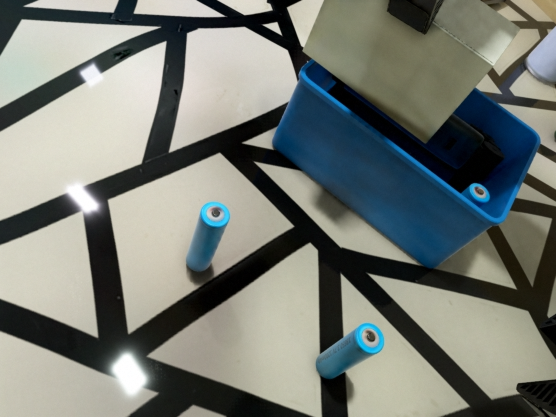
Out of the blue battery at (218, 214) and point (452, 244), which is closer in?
the blue battery at (218, 214)

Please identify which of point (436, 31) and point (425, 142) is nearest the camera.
point (436, 31)

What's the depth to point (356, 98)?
43 cm

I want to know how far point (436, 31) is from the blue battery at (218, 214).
17 cm

